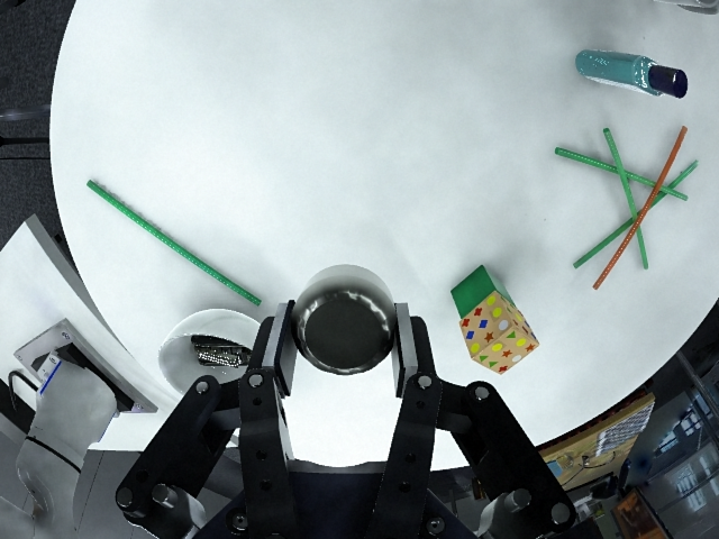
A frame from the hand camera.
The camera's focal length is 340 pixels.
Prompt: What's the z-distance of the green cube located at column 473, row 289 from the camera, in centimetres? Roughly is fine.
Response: Roughly 35 centimetres.

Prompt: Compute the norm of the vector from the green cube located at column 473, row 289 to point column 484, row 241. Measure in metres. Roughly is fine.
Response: Roughly 0.05 metres.

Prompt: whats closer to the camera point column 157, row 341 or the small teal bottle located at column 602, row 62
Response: The small teal bottle located at column 602, row 62.

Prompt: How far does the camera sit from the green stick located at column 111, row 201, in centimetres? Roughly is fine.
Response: Roughly 29 centimetres.

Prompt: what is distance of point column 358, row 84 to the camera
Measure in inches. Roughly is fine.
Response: Roughly 10 inches.

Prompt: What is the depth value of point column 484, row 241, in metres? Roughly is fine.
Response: Roughly 0.35 metres.

